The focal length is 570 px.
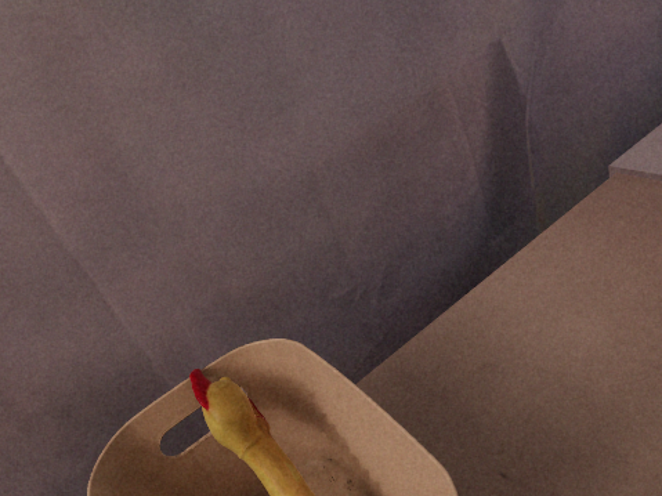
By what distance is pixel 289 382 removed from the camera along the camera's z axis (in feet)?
1.531

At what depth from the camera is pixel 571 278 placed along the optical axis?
61.1 cm

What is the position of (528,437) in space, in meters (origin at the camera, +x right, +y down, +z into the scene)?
(0.167, 0.160, 0.470)

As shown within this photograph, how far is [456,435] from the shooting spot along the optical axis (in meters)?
0.493

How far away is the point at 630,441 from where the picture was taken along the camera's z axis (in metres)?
0.438

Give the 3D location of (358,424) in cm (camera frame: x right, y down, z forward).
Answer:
(2.1, 12.8, 40.6)

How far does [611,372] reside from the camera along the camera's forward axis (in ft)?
1.628

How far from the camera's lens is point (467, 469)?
0.464 metres

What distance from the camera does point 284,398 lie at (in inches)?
18.80

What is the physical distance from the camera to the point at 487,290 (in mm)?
638

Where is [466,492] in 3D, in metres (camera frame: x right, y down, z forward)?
(0.109, 0.196, 0.447)

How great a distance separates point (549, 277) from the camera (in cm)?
62.4
